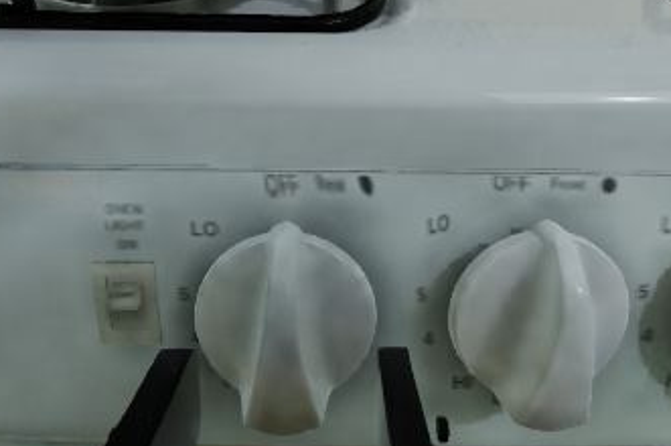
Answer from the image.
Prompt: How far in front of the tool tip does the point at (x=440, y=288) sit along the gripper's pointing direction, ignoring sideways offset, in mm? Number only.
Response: 40

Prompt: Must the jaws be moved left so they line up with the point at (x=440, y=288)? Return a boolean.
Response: false

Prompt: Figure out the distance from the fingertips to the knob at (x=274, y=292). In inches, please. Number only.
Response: 0.8

